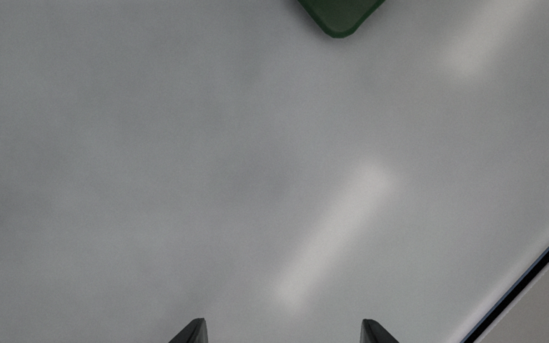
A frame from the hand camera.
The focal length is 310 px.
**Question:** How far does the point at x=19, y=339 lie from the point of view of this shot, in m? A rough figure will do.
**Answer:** 0.15 meters

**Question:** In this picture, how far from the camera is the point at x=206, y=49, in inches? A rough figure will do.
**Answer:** 5 inches

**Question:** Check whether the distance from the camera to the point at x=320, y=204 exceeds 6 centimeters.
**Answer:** Yes

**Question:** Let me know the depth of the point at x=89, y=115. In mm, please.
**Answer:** 127 millimeters

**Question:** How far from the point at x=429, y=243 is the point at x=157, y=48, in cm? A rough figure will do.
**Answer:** 15 centimeters

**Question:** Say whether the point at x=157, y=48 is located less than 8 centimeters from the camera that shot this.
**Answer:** No

